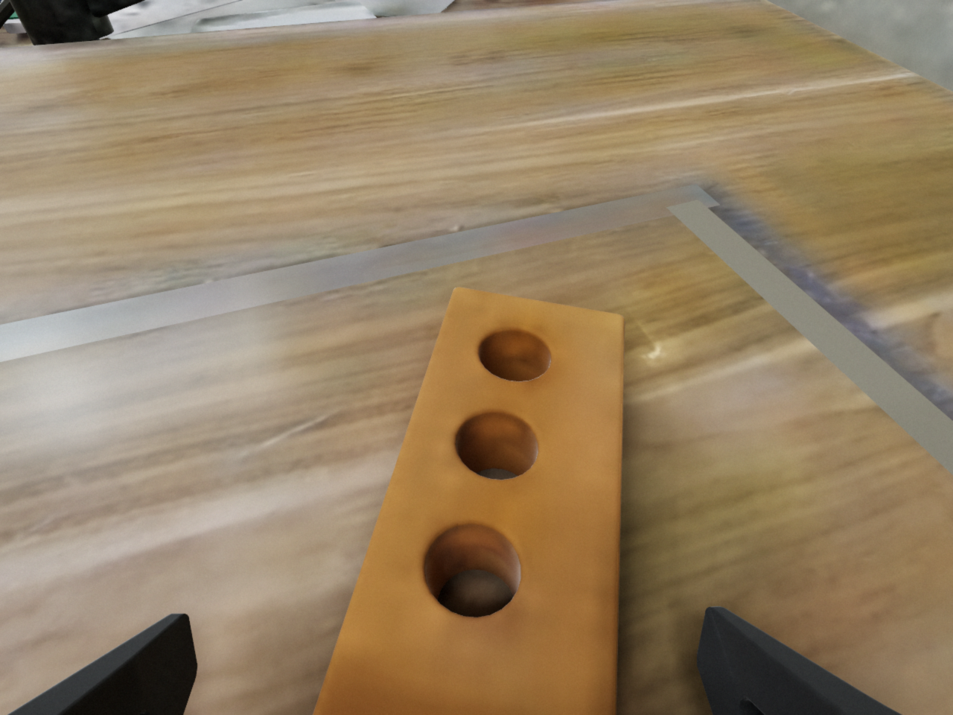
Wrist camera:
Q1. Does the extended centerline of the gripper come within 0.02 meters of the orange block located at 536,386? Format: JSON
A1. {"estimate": false}

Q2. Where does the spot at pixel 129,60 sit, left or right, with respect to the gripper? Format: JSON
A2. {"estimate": "left"}

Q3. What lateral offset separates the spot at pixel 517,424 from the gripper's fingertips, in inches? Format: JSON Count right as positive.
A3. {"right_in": 0.6}

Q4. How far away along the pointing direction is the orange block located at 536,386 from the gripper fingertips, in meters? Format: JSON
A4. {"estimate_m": 0.045}

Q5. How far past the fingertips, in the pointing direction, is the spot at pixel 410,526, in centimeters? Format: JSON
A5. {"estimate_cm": 1.5}

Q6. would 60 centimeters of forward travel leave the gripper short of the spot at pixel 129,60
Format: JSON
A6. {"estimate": false}

